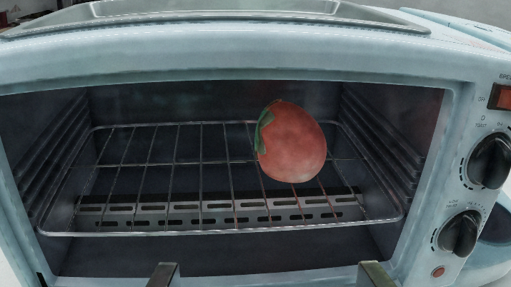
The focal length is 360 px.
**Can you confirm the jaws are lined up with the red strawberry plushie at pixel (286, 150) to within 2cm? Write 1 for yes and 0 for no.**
0

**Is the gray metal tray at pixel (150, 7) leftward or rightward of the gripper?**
Left for the gray metal tray at pixel (150, 7).

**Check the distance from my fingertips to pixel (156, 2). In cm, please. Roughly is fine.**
That's about 23cm.

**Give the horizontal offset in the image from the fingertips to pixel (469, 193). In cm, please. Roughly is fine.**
I'd say 13cm right.

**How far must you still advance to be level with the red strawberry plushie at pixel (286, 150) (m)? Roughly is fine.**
The red strawberry plushie at pixel (286, 150): 0.11m.

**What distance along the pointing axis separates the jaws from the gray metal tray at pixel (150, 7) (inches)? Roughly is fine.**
6in ahead.

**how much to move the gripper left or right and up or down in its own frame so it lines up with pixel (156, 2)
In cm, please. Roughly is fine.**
Move the gripper 8cm left and 15cm up.

